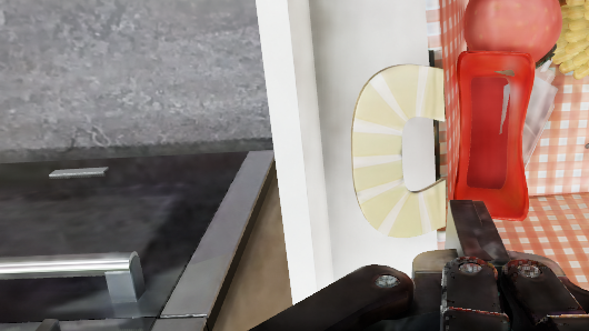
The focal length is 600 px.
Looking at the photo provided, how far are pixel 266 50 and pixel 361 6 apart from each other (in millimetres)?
102

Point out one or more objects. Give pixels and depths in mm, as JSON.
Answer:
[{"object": "oven door", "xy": [7, 233], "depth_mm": 765}, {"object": "red container", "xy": [502, 166], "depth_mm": 324}]

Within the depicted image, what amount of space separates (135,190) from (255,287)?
304 millimetres

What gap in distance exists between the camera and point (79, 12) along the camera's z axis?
43.02 inches

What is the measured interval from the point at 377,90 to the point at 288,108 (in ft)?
0.14

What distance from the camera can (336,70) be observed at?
354mm

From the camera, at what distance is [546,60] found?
0.963 ft

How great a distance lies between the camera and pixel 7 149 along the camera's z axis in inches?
47.34

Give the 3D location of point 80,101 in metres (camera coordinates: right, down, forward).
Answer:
(-0.389, -0.116, 1.151)

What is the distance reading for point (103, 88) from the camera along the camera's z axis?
1.14 metres

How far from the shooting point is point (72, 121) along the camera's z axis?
1.17m

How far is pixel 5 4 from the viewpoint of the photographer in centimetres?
110.4

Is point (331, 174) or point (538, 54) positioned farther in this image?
point (331, 174)

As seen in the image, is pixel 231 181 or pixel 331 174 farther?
pixel 231 181

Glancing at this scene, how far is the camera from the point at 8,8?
1105 millimetres

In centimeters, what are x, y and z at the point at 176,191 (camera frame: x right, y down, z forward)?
(-16.0, 3.7, 84.3)

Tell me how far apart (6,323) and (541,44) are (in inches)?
20.56

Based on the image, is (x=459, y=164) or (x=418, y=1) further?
(x=418, y=1)
